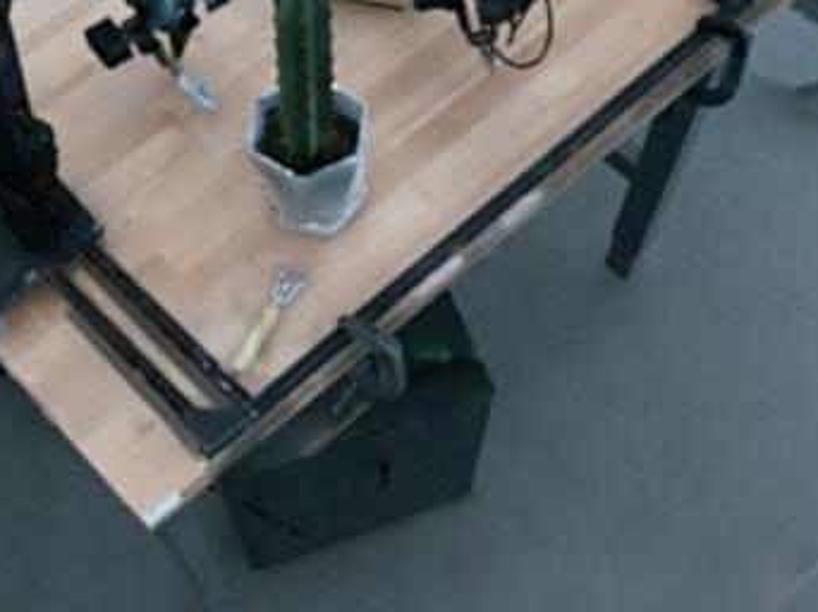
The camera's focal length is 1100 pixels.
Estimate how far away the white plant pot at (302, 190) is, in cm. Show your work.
Physical span ≈ 13.3 cm
Edges: (251, 162), (365, 159)
Span in the image = √((365 - 251)² + (162 - 159)²) = 114 px
Depth = focal length × physical span / span in the image = 1100 × 13.3 / 114 = 128.3 cm
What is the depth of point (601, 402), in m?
2.177
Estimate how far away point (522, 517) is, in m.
2.097
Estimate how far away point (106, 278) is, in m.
1.364
